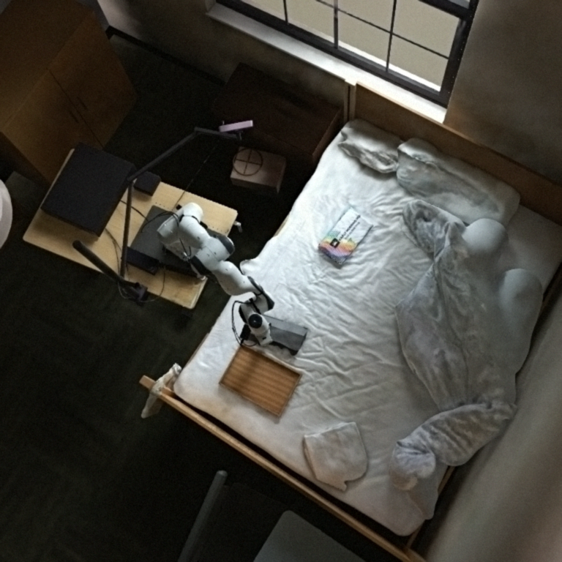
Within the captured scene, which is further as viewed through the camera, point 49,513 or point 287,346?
point 49,513

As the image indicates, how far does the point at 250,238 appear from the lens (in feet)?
15.016

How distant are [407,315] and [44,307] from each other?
2422mm

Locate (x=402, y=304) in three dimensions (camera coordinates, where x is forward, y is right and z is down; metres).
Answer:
(3.619, 0.640, 0.121)

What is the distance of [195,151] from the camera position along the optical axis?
478.9 centimetres

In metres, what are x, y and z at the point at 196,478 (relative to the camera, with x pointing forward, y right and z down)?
(4.170, -0.512, 1.194)

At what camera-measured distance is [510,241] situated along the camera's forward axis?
3757 mm

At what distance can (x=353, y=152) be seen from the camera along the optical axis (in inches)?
154.51

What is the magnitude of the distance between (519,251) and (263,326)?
1490 millimetres

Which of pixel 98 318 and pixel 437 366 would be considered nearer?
pixel 437 366

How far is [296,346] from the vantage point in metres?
3.629

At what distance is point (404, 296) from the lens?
3727 millimetres

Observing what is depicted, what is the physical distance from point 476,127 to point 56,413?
3.031 metres

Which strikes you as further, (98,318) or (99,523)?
(98,318)

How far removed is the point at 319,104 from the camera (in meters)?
4.120

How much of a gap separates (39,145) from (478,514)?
10.380ft

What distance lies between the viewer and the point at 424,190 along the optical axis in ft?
12.551

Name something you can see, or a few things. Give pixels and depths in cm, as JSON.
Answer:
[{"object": "white cloth bag", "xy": [150, 409], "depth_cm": 364.1}, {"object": "white folded cloth", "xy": [328, 462], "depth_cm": 347.6}, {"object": "wooden tray", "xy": [252, 377], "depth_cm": 364.4}, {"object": "white pillow", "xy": [455, 184], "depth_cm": 373.9}, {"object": "light grey crumpled blanket", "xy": [459, 341], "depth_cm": 345.3}]
